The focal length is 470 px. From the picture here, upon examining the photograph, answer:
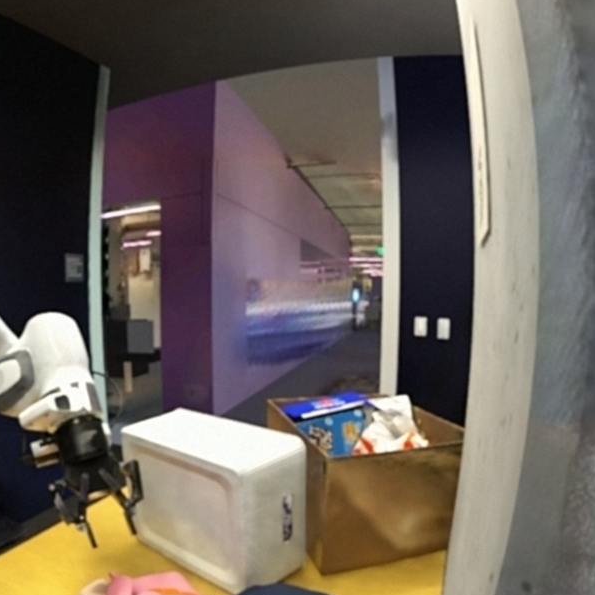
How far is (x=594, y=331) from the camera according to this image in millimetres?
169

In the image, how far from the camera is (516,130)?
0.257 m

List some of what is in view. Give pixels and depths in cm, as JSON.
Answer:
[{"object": "storage container", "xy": [194, 499], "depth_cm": 79.7}]

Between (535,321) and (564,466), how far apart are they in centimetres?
6.7

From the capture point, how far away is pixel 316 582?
31.17 inches

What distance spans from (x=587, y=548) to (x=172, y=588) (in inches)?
23.44

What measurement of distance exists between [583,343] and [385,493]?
76.3 cm

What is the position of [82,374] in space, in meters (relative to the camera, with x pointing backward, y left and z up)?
(-0.623, 0.309, -0.102)

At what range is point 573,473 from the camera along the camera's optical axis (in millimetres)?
170

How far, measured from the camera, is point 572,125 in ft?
0.579

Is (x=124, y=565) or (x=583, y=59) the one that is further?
(x=124, y=565)

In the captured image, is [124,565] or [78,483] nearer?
[78,483]

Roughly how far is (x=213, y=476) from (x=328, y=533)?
256 millimetres

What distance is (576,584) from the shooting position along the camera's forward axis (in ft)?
0.540

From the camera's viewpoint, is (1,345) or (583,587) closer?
(583,587)

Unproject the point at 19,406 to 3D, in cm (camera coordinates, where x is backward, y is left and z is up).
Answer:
(-60.0, 41.2, -14.5)

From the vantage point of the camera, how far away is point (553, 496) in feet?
0.580

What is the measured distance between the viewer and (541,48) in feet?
0.615
